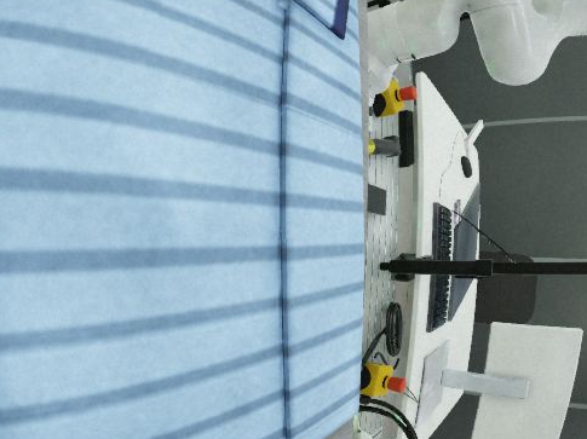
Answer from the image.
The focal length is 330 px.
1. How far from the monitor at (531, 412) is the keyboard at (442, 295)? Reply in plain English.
Taking depth into account, the keyboard at (442, 295) and the monitor at (531, 412) are 521 mm apart.
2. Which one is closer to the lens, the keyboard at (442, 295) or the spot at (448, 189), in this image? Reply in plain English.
Of the keyboard at (442, 295) and the spot at (448, 189), the lower depth value goes to the keyboard at (442, 295).
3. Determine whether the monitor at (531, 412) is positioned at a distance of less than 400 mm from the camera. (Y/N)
N
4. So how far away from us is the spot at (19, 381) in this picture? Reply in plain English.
Measured from the camera, the spot at (19, 381) is 72 mm away.
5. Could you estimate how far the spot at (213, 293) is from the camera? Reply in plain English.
The spot at (213, 293) is at a depth of 135 mm.
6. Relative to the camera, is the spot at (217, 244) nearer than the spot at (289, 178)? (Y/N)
Y
